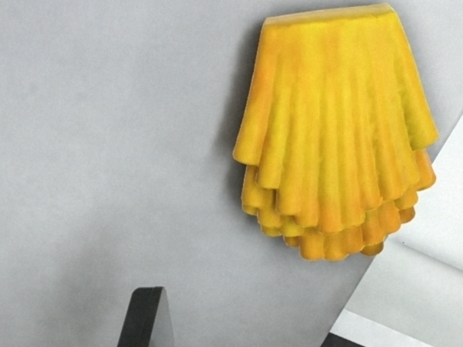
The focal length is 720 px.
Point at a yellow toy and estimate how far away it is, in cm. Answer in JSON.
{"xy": [359, 89], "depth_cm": 17.0}
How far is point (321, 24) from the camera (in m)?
0.167
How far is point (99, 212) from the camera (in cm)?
20.8
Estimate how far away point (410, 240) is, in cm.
39.3
